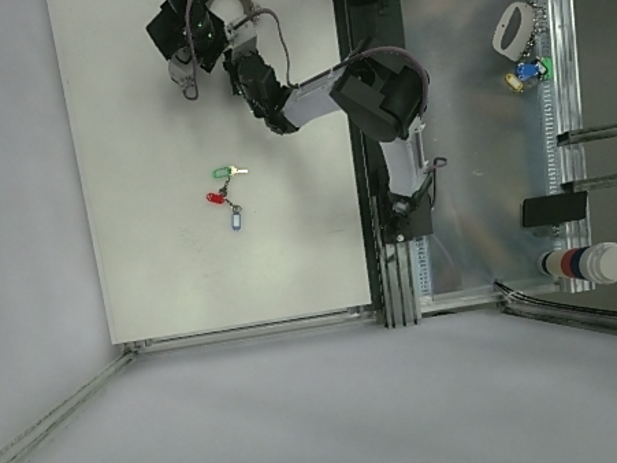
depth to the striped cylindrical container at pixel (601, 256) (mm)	858
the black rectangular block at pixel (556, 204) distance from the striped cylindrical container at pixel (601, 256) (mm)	195
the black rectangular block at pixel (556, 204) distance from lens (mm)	1012
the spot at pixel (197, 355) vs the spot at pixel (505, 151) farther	spot at pixel (505, 151)
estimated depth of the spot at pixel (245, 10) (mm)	887
